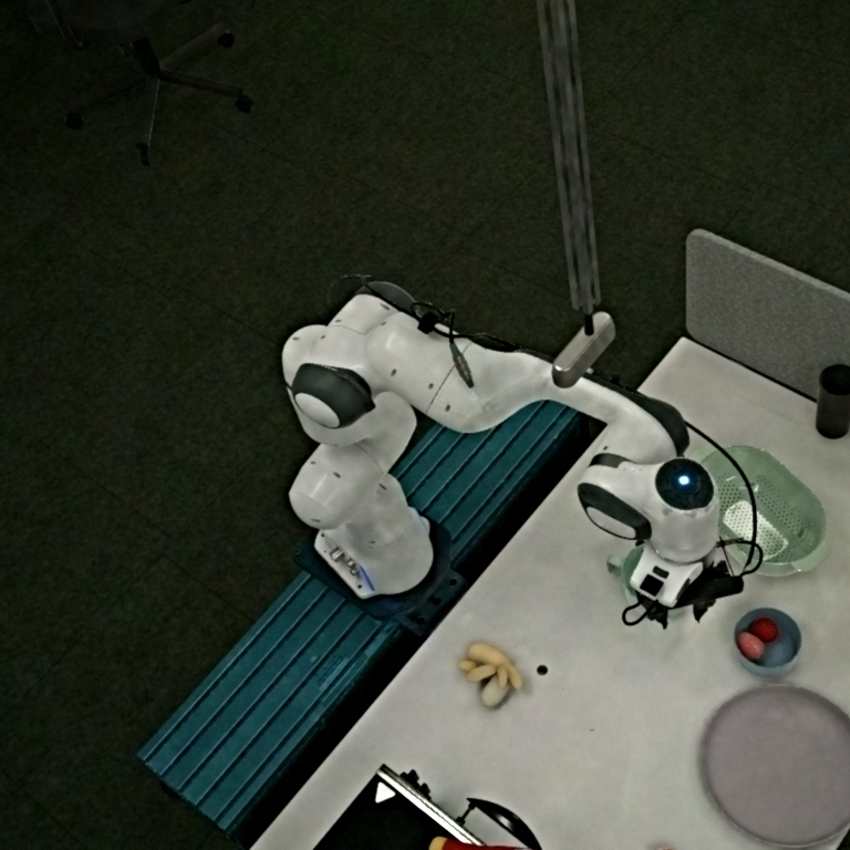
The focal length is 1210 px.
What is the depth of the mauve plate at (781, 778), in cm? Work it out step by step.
Physical size: about 26.9 cm
Edge pixels: (723, 704), (847, 827)
Size in pixels = sqrt((847 - 723)^2 + (827 - 704)^2) = 175 px
Depth = focal length * physical size / size in pixels = 1210 * 26.9 / 175 = 186.0 cm
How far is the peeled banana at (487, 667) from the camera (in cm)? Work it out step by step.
Physical size: about 10.7 cm
Edge pixels: (472, 645), (505, 694)
Size in pixels = sqrt((505 - 472)^2 + (694 - 645)^2) = 59 px
Depth = focal length * physical size / size in pixels = 1210 * 10.7 / 59 = 219.4 cm
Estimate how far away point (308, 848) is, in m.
2.010
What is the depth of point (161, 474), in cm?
321.0
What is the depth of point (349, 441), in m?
1.783
